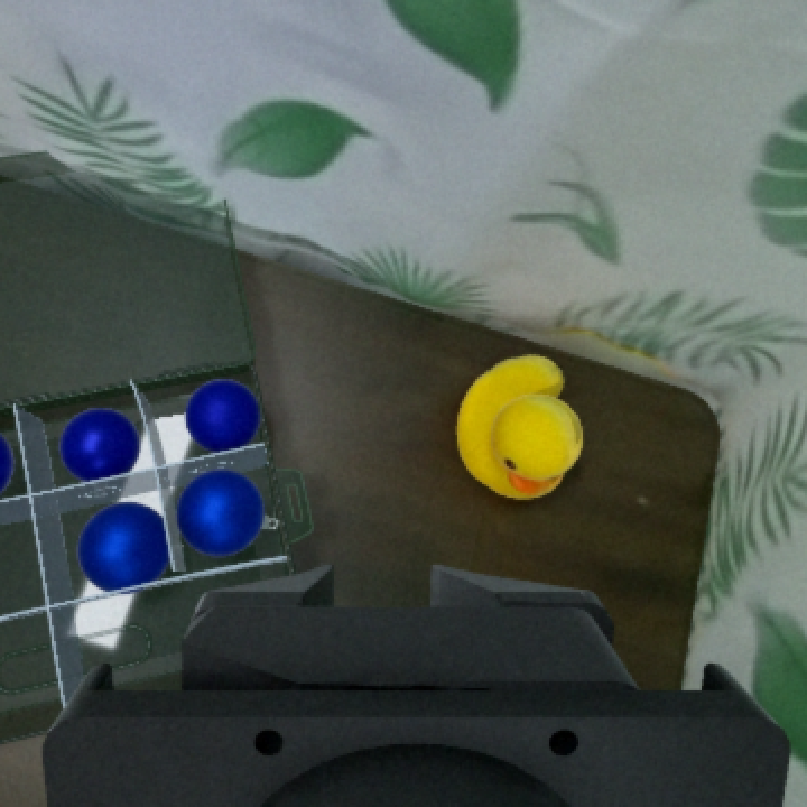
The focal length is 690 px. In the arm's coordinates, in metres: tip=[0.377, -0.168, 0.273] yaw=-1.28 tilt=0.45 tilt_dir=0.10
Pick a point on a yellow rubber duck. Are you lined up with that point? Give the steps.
Yellow rubber duck: at (492, 424)
Where the gripper would land: (327, 575)
Error right in the picture ~ 0.106 m
Error up in the picture ~ 0.098 m
Picture right, in the arm's axes = (cos(yaw), sin(yaw)) = (cos(-1.28), sin(-1.28)) = (0.287, -0.958)
Picture up, in the arm's axes = (-sin(yaw), cos(yaw)) = (0.958, 0.287)
Move = error right * picture right + error up * picture up = 0.106 * (0.287, -0.958) + 0.098 * (0.958, 0.287) = (0.124, -0.073) m
Goal = tip + move = (0.377, -0.168) + (0.124, -0.073) = (0.501, -0.241) m
Length of the move = sqrt(0.124**2 + (-0.073)**2) = 0.144 m
Lined up (within 0.02 m)? 0.144 >= 0.02, so no
